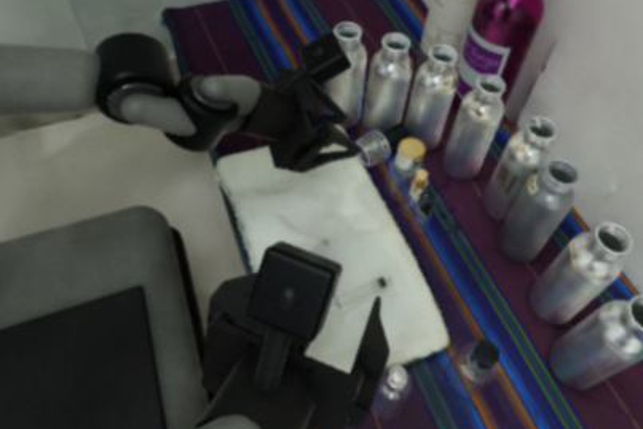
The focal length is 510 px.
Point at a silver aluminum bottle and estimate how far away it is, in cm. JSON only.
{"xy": [536, 224], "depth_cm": 55.6}
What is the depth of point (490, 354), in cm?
46.9
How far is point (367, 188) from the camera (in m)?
0.659
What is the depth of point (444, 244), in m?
0.627
